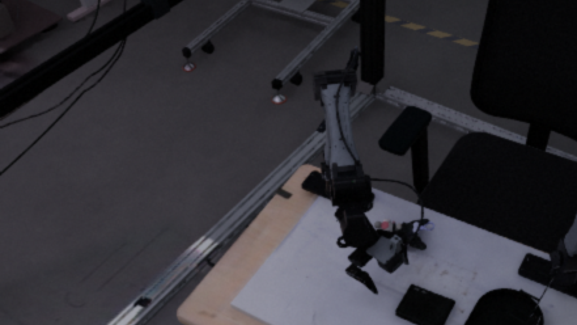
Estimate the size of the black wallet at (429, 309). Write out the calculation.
Physical size ≈ 11.1 cm
Opposite edges: (403, 298), (447, 317)
Size in the image = √((447 - 403)² + (317 - 298)²) = 48 px
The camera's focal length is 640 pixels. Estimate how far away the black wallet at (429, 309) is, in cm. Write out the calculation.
Depth = focal length × physical size / size in the image = 640 × 11.1 / 48 = 148.0 cm
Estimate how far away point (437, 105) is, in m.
2.907
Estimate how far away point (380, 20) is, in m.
2.741
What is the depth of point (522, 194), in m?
1.986
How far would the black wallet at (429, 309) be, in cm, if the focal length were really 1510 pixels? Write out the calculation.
Depth = focal length × physical size / size in the image = 1510 × 11.1 / 48 = 349.2 cm
